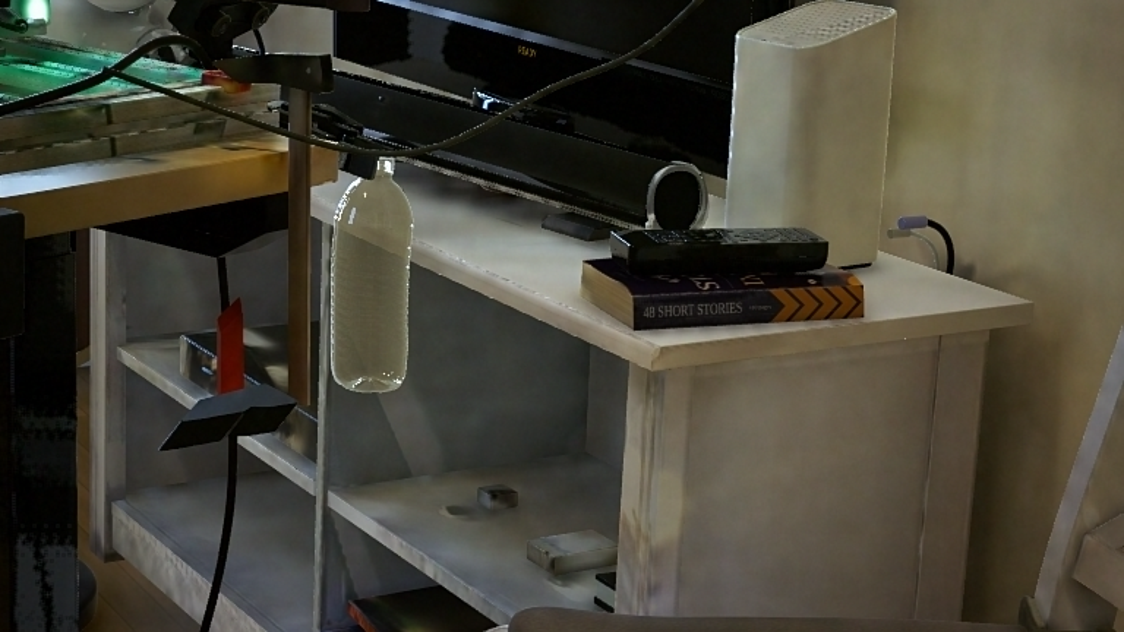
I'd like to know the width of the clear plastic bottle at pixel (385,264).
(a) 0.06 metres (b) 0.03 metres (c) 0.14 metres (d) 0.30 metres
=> (a) 0.06 metres
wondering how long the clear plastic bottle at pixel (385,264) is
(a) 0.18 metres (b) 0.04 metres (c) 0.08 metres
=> (a) 0.18 metres
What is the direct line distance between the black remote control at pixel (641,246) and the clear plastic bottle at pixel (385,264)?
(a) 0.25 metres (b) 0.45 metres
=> (a) 0.25 metres
